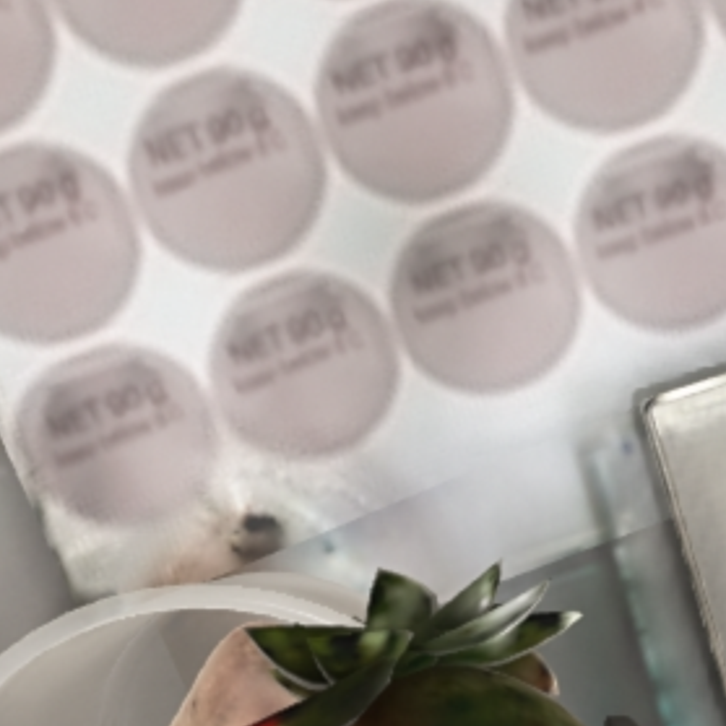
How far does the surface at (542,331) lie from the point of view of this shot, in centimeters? 19.4cm.
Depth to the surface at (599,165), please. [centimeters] 19.2cm.
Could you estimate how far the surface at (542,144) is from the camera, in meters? 0.193m.
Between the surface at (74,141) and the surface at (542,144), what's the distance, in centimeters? 9.0cm.
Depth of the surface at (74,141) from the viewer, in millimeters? 199mm.
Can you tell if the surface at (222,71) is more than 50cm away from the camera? No.
